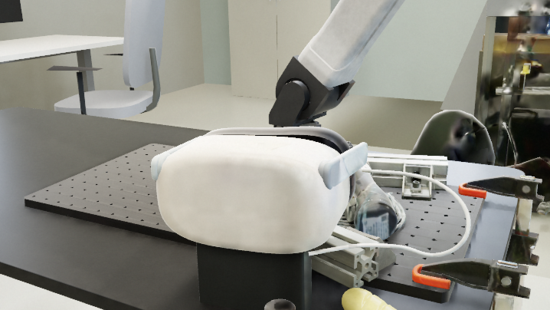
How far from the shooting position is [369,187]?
27.00 inches

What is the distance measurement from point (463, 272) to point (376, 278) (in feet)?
0.281

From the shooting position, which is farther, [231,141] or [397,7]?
[397,7]

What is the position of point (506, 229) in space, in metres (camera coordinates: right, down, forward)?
(0.295, 0.094, 0.712)

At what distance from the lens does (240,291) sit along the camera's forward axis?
54.3 centimetres

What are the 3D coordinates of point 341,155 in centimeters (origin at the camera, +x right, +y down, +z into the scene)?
(6.0, 0.0, 50.1)

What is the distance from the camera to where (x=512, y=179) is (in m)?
0.758

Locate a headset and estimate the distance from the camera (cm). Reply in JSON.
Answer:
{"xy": [295, 173], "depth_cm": 47.1}

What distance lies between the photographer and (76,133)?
1.179 metres

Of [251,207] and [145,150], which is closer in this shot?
[251,207]

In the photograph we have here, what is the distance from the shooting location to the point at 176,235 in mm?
687

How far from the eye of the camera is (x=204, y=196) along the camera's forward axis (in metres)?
0.504

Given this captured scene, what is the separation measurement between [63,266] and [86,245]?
0.170ft

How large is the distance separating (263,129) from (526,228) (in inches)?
17.06

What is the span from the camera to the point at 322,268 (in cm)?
58.2

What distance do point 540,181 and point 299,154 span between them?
1.381 ft

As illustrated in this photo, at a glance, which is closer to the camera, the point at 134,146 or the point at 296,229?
the point at 296,229

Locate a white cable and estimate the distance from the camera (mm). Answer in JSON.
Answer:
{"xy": [416, 251], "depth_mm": 496}

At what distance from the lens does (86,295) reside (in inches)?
23.12
